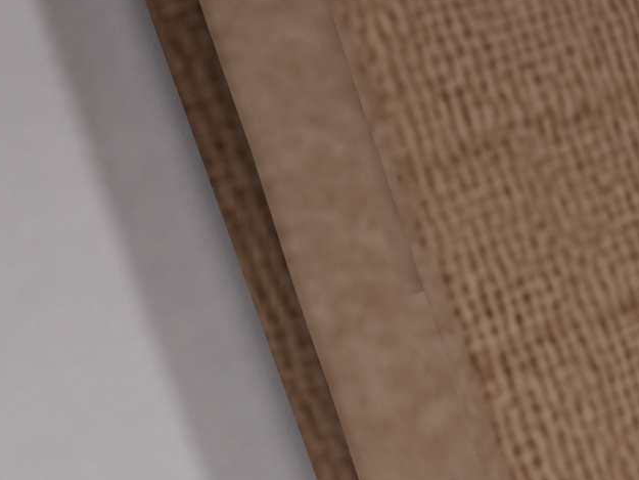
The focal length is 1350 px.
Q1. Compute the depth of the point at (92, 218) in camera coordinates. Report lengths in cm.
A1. The point at (92, 218) sits about 18.5 centimetres away.

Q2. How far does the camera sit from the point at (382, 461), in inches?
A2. About 7.0 inches.

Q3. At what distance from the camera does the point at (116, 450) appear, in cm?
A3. I'd say 18.3 centimetres.

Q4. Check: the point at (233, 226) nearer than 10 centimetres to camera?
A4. no

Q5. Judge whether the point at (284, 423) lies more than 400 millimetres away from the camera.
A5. no

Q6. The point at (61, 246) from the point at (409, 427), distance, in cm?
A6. Estimated: 5.3 centimetres.

